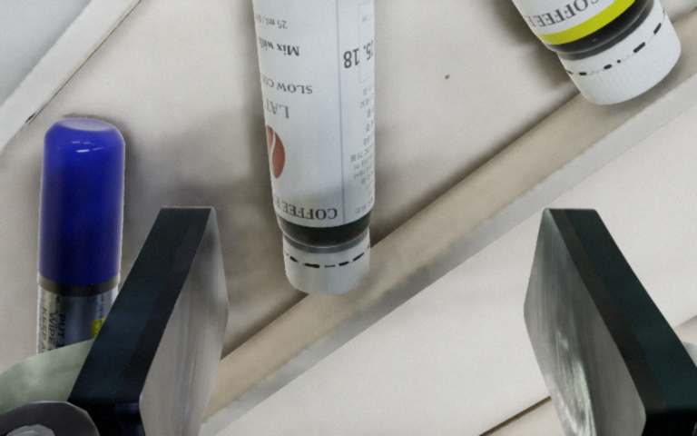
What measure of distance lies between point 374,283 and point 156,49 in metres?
0.07

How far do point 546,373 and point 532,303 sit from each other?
0.01 meters

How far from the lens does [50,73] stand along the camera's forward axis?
0.12 metres

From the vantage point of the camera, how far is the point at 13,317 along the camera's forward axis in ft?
0.60

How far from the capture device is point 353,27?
11.9cm

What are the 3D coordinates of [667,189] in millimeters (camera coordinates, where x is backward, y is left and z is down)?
(-167, -84, -7)

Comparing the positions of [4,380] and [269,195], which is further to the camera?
[269,195]

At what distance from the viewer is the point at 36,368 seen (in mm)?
68

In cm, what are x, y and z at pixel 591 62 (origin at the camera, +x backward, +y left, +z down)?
(-12.6, -4.8, -3.1)

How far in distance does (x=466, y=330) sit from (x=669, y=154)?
74 millimetres

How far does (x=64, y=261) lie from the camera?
143mm

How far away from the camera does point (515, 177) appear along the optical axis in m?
0.14

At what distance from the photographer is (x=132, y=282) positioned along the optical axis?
2.97 inches

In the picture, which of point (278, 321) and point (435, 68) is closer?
point (435, 68)

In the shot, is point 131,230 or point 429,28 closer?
point 429,28

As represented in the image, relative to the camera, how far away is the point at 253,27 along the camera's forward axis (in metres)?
0.14
